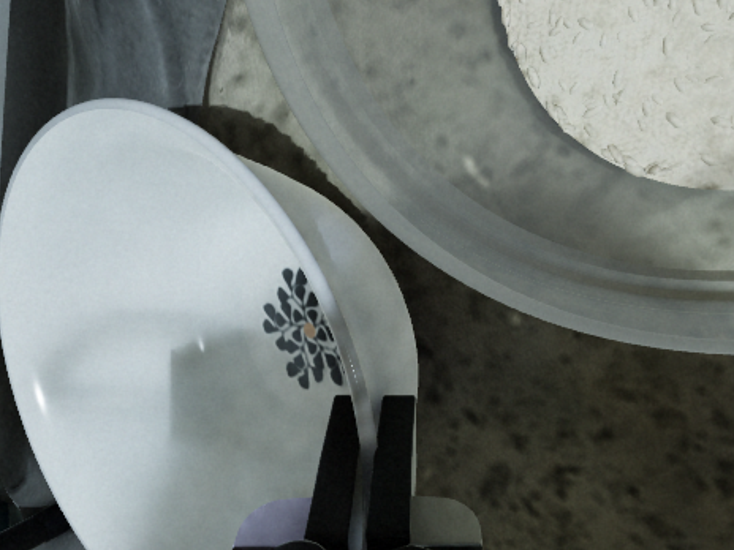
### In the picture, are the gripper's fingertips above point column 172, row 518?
Yes.

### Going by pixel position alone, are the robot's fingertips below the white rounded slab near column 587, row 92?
Yes.

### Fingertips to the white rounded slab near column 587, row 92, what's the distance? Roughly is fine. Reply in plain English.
My estimate: 9cm.

